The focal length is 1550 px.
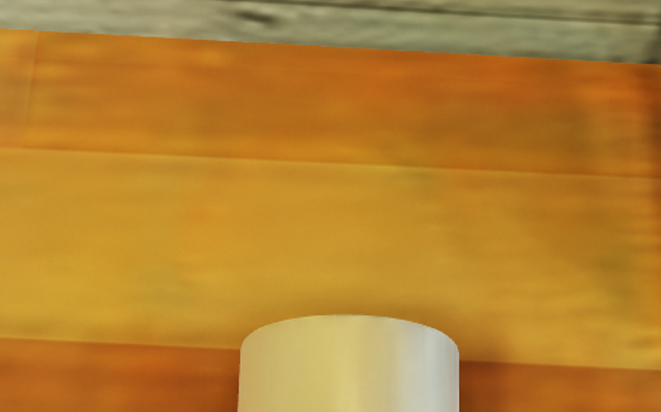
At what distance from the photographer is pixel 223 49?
0.239 meters

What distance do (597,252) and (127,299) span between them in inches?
2.70

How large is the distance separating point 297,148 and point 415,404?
5.6 cm

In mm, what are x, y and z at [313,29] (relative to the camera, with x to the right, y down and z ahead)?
(-3, -27, 234)

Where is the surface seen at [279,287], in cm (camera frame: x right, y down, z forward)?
(-0.7, 1.2, 22.4)

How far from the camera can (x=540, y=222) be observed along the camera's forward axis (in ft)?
0.744

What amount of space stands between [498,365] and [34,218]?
0.071 m

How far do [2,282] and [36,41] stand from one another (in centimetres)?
3.9

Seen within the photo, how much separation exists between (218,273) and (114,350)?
0.019 metres

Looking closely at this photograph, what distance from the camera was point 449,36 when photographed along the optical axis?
23.3cm

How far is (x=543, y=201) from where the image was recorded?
22.8cm

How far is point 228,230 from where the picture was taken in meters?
0.228

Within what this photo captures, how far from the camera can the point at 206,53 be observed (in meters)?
0.239

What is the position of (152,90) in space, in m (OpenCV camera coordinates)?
(-0.027, -0.018, 0.237)

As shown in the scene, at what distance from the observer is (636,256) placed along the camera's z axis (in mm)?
224

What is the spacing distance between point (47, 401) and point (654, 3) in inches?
4.04

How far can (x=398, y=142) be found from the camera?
0.762ft

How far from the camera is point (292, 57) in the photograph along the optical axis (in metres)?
0.238
